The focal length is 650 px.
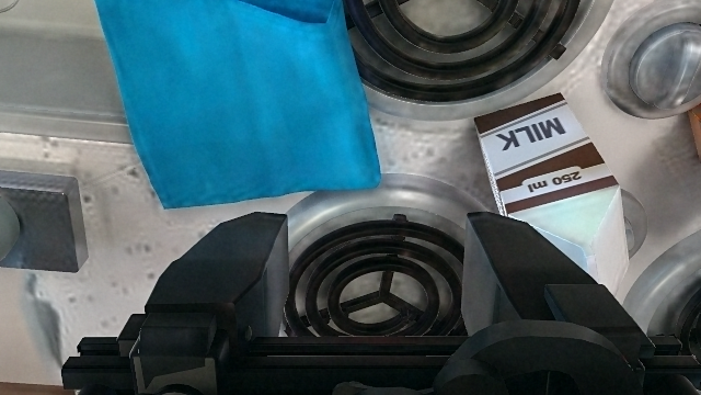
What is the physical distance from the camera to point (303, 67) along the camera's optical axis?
24.6 centimetres

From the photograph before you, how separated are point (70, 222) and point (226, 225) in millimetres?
202

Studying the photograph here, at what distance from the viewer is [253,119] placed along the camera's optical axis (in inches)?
10.80

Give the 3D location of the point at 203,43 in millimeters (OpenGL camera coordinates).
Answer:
(-58, 60, -255)

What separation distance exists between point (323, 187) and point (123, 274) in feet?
0.411

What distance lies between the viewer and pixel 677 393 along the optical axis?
97 millimetres

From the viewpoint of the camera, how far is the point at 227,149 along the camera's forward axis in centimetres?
28.6

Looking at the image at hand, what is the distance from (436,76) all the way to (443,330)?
0.476ft

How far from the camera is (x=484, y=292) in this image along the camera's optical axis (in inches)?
4.93

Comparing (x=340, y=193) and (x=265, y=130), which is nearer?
(x=265, y=130)

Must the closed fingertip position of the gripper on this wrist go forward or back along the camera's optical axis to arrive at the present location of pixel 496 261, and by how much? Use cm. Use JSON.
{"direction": "back", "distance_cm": 2.8}

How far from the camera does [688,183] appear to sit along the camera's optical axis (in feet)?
1.029

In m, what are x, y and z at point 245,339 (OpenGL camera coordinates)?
(-0.017, -0.022, -0.103)

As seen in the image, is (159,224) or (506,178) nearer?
(506,178)

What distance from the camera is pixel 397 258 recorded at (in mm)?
319

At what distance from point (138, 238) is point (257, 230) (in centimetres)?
21.5

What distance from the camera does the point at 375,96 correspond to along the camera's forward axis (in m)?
0.271

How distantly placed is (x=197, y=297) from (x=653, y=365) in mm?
72

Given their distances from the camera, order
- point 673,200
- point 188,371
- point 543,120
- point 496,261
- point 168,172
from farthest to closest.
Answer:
point 673,200
point 168,172
point 543,120
point 496,261
point 188,371

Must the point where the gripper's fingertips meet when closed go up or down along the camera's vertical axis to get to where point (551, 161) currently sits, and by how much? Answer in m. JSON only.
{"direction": "up", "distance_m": 0.028}

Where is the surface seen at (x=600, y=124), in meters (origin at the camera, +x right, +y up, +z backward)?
(0.113, 0.033, -0.295)

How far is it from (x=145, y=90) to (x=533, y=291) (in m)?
0.208

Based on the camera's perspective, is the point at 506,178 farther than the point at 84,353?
Yes

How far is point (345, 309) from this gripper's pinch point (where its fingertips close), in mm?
199

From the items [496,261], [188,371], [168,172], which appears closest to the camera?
[188,371]

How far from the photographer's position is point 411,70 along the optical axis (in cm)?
25.8

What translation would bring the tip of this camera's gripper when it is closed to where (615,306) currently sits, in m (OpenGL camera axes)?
(0.035, -0.002, 0.046)
